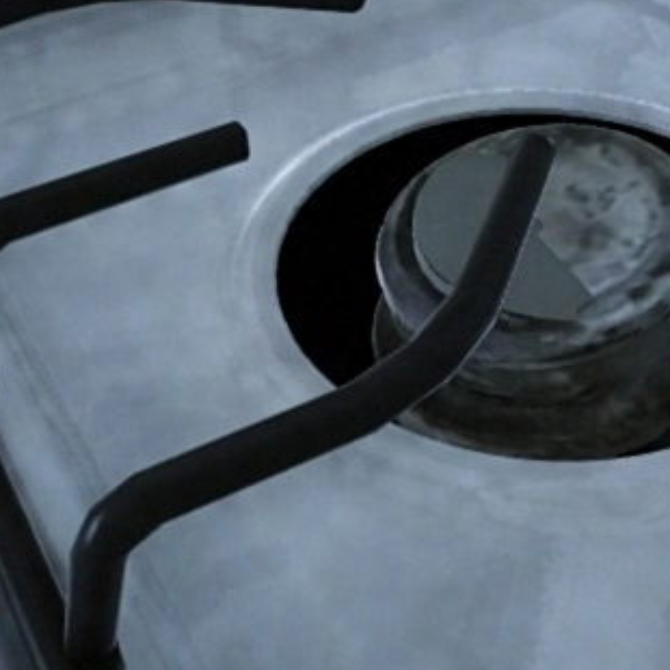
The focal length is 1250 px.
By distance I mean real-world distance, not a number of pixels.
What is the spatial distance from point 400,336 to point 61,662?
0.347ft

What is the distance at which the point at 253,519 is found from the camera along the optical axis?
0.660 feet

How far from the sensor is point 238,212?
260 mm

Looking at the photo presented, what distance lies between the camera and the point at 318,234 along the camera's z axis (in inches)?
13.44

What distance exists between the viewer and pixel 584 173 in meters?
0.24

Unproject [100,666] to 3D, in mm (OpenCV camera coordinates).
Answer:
(-29, 40, 151)

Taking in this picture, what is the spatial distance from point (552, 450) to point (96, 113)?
0.13 meters

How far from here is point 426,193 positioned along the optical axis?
0.24m

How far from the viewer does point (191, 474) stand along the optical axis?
13.8cm

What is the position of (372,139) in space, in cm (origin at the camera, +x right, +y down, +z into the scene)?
(0.8, -4.3, 27.2)

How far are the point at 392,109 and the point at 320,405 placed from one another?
0.15m

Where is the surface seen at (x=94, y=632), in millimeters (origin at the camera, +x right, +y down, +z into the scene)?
(-29, 35, 147)

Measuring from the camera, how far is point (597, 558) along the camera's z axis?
0.633 ft

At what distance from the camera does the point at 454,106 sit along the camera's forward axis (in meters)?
0.28

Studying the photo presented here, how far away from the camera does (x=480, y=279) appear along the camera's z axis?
158 mm
